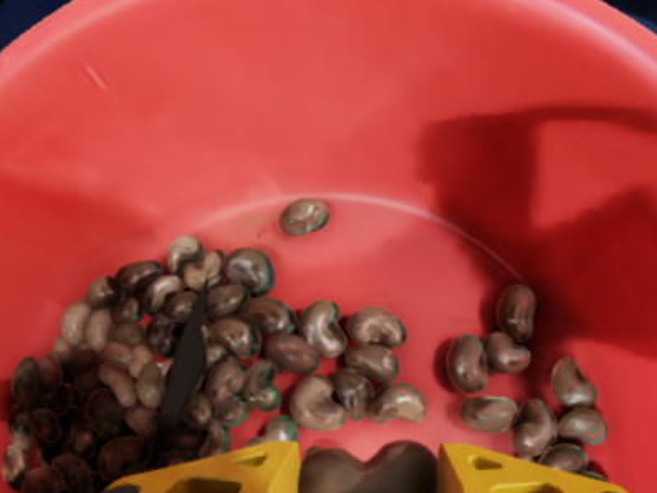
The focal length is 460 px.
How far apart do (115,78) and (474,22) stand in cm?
17.3

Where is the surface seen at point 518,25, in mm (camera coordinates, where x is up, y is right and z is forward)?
(98, 79, 174)

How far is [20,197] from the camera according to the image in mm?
213

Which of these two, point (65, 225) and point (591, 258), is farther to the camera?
point (65, 225)

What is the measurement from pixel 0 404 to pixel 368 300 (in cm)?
23.4

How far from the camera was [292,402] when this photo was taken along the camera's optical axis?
235mm

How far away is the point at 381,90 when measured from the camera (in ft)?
0.769

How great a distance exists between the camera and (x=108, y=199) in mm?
254

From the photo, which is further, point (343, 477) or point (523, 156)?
point (523, 156)

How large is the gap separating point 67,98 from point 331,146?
0.495 feet

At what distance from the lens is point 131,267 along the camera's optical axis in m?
0.271

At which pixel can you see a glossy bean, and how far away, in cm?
(469, 361), 23.2 cm

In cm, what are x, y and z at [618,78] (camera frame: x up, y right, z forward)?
(7.3, 11.6, 15.7)

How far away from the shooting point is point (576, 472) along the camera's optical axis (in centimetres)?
20.1

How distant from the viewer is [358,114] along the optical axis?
0.250 m

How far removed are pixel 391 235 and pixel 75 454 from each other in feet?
0.773

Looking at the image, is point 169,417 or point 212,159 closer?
point 169,417

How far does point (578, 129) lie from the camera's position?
0.619 ft
